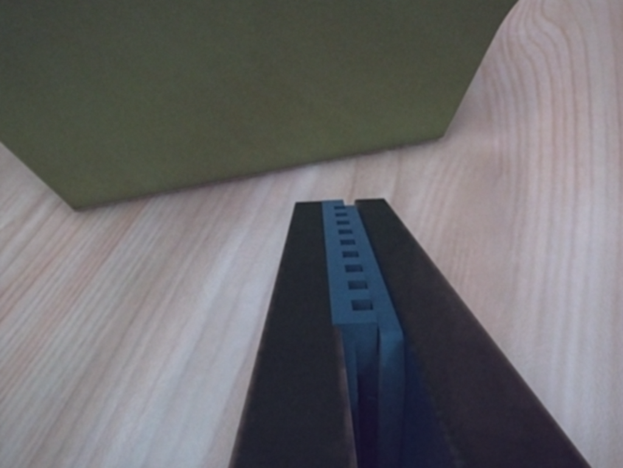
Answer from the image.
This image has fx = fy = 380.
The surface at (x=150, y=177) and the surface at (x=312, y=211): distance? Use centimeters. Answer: About 8.4 cm
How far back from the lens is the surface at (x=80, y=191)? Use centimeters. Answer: About 12.7 cm
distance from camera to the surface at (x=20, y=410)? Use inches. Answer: About 4.2 in
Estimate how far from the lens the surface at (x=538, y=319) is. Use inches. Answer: About 4.4 in
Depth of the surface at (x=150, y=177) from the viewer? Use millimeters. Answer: About 128 mm
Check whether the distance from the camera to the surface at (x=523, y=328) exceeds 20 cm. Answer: No
